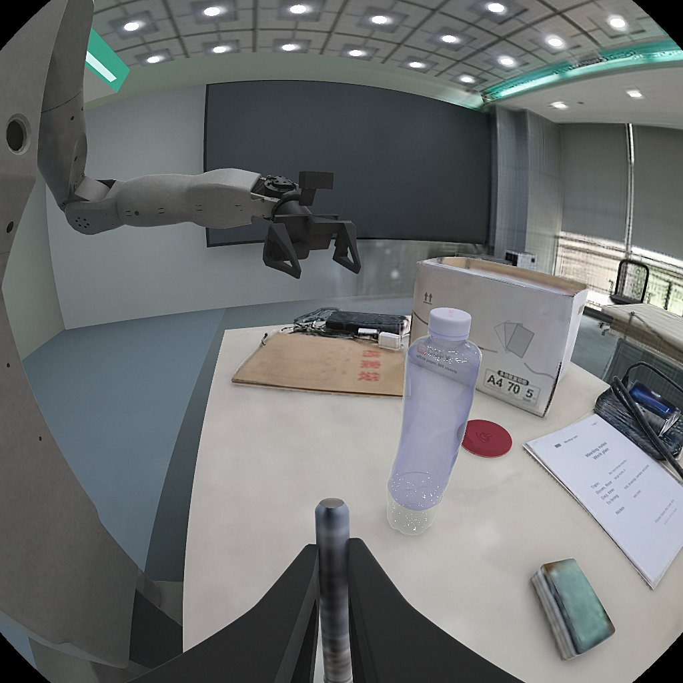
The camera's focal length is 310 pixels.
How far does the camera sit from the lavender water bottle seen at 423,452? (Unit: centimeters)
I'd estimate 23 centimeters.
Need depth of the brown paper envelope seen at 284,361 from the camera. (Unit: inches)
26 inches.
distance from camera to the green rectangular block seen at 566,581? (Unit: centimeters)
Estimated at 17 centimeters.
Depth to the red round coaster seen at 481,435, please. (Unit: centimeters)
The red round coaster seen at 481,435 sits about 42 centimeters away.
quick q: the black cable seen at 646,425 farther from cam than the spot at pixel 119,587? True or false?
True.
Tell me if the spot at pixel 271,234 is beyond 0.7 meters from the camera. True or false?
False.
